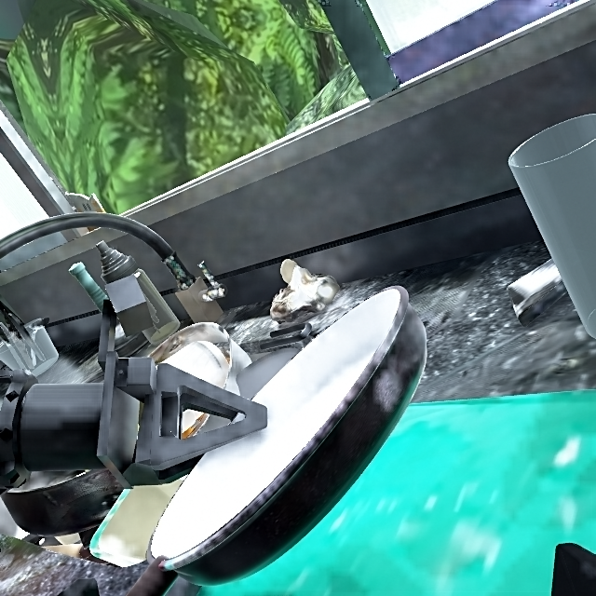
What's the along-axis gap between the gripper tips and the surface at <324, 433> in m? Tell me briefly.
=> About 0.141 metres along the axis.
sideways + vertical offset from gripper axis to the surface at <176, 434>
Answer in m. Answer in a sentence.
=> In gripper coordinates, pointing the fingers straight at the surface at <176, 434> calls for a shift of 0.079 metres left and 0.133 metres down.
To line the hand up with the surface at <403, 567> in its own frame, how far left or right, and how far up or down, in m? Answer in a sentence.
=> The gripper should go 0.060 metres right and 0.187 metres down.
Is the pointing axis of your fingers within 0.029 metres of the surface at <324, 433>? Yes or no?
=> no
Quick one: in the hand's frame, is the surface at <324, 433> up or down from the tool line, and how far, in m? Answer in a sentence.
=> The gripper's vertical error to the surface at <324, 433>, expressed in its own frame, is 0.054 metres down.
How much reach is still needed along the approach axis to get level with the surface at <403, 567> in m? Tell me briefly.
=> 0.213 metres.
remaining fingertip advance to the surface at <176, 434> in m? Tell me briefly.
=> About 0.273 metres, forward only.
